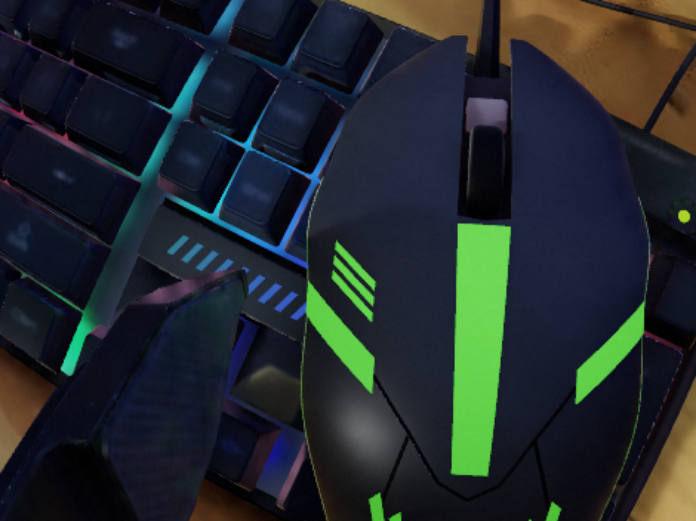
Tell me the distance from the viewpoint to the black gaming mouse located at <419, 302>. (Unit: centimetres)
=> 10.4 centimetres
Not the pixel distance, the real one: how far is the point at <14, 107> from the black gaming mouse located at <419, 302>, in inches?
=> 5.4 inches
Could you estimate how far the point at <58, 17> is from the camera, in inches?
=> 6.3 inches
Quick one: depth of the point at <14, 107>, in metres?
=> 0.169 metres
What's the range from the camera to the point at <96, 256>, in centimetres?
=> 16.2 centimetres
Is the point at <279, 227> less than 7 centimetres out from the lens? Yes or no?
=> no
